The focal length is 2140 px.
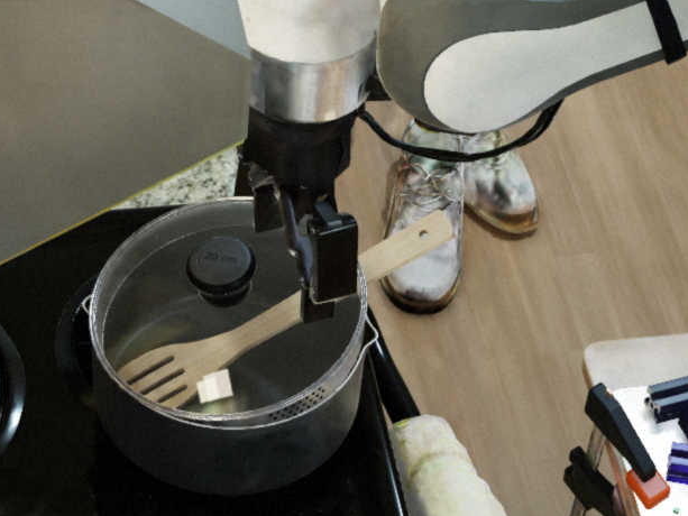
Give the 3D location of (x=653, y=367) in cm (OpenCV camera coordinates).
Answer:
(27.5, 9.7, 189.7)

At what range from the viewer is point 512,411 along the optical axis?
2.842m

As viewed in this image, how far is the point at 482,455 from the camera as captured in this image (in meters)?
2.788

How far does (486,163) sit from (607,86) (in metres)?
0.335

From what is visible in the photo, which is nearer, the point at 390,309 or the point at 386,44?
the point at 386,44

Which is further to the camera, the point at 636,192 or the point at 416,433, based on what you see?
the point at 636,192

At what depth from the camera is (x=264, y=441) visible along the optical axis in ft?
5.021

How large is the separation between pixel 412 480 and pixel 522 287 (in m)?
1.301

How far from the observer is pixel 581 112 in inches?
127.56

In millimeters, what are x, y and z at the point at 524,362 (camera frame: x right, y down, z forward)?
(245, 142, 2900)

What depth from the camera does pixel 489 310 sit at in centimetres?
295.9

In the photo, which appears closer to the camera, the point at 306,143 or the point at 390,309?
the point at 306,143

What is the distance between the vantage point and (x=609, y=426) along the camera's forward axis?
71.15 inches

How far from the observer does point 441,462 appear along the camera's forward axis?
1.711 meters

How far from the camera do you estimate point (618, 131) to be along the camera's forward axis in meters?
3.218

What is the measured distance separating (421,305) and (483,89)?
1.805 metres

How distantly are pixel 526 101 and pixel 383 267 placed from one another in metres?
0.448
